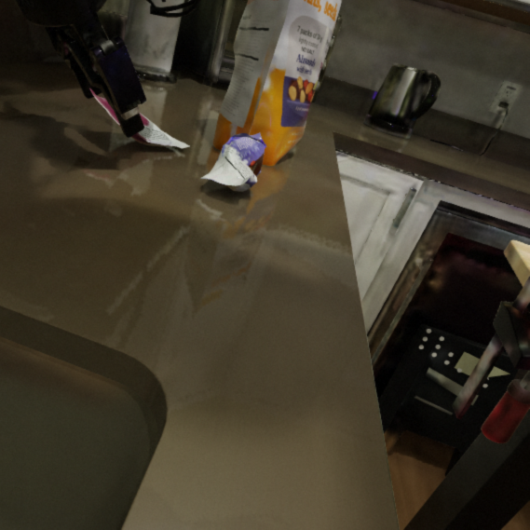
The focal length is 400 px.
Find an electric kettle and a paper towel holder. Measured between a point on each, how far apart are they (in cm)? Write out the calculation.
Electric kettle: at (409, 88), depth ≈ 124.8 cm
Paper towel holder: at (167, 75), depth ≈ 97.6 cm
Difference in the image plane ≈ 72.4 cm
Depth difference = 124.8 - 97.6 = 27.2 cm
Straight-line distance = √(difference in the image plane² + depth difference²) = √(72.4² + 27.2²) = 77.3 cm
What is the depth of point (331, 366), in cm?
21.4
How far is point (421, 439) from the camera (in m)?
1.402
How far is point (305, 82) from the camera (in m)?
0.537
